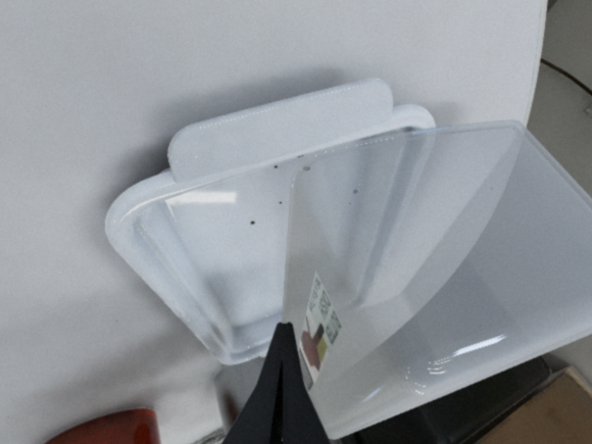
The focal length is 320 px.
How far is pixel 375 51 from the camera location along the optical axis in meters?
0.094

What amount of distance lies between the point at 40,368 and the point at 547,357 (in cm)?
130.6

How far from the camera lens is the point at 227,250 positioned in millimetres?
133

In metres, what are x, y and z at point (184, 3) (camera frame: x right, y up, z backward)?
(-0.023, 0.046, -0.068)

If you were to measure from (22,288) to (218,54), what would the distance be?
0.102 meters

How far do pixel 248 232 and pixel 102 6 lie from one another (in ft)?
0.272

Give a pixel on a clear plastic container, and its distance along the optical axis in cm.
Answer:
(489,251), 7.2 cm

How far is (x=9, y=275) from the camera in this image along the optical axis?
0.103m

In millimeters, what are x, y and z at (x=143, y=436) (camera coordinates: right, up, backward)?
(-112, -158, -232)

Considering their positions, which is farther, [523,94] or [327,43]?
[523,94]

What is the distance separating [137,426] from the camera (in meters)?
0.233

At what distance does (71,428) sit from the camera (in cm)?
21.8

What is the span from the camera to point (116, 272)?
0.121 meters

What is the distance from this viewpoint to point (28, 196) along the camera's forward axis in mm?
86

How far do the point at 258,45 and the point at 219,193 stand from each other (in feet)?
0.154

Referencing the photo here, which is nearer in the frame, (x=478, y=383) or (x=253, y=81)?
(x=253, y=81)

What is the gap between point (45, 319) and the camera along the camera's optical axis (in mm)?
126

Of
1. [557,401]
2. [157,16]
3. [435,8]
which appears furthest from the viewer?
[557,401]
